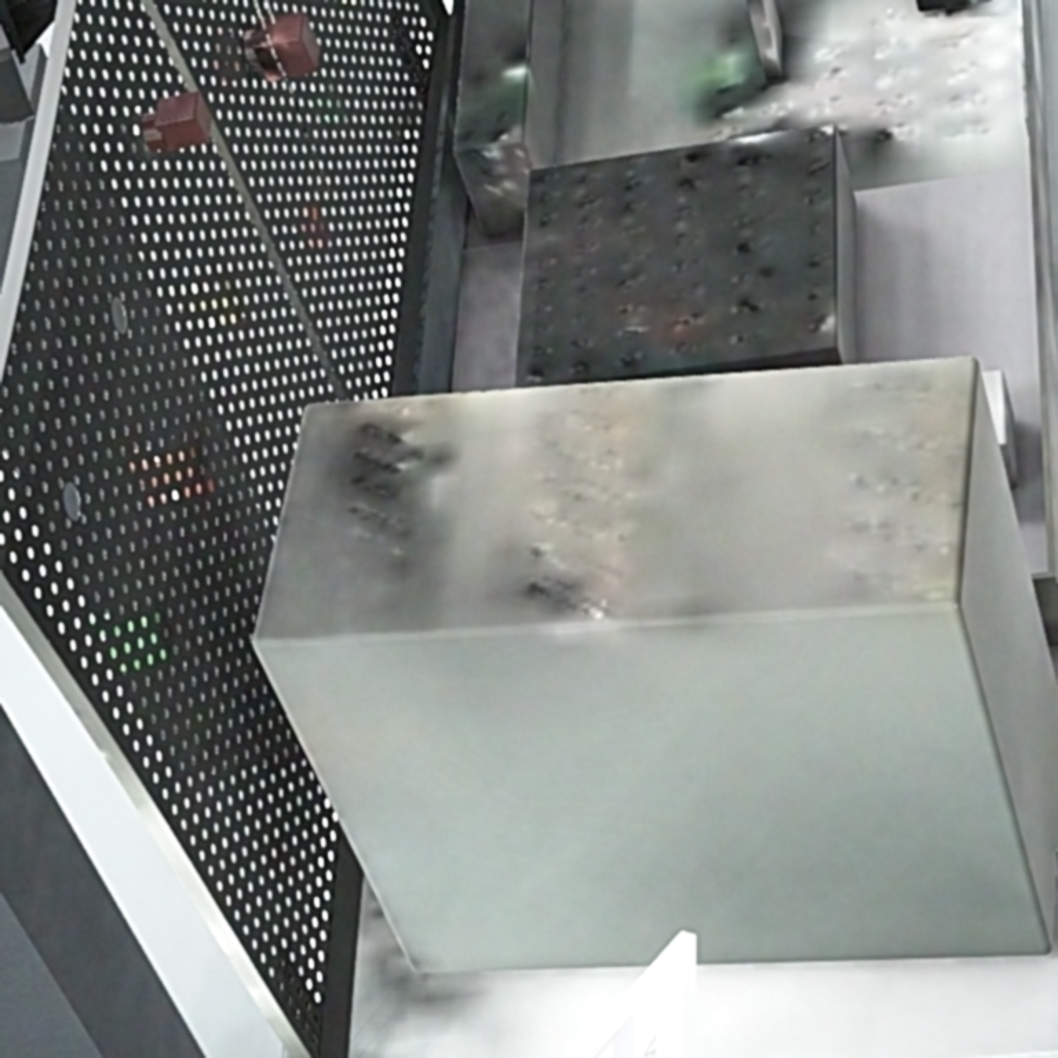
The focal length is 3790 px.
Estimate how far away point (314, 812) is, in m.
2.500
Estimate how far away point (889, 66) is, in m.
2.915
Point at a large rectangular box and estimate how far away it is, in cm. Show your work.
Location: (646, 729)
Opposite edges: (283, 707), (1049, 653)
Span in the image = √((1049 − 283)² + (707 − 653)²) = 768 px
True span ≈ 47.4 cm
Depth = focal length × true span / span in the image = 3790 × 47.4 / 768 = 233.9 cm
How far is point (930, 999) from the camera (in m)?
2.369
